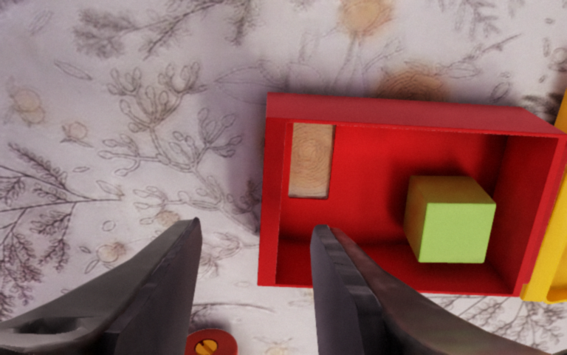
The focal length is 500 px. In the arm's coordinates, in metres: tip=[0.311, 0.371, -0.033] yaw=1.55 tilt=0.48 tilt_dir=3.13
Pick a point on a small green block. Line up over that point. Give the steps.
Small green block: at (439, 203)
Spot straight below the gripper: (261, 148)
Offset right in the image ≈ 0.064 m
Offset up in the image ≈ -0.008 m
Image right, in the arm's axes = (cos(yaw), sin(yaw)) = (cos(1.55), sin(1.55)) = (0.021, 1.000)
Image up, in the arm's axes = (-sin(yaw), cos(yaw)) = (-1.000, 0.021)
Move = offset right × image right + offset up × image up = 0.064 × (0.021, 1.000) + (-0.008) × (-1.000, 0.021) = (0.009, 0.064) m
Target = tip + move = (0.311, 0.371) + (0.009, 0.064) = (0.320, 0.435) m
Distance to move = √(0.009² + 0.064²) = 0.065 m
Already lined up (within 0.02 m)? 0.065 ≥ 0.02, so no
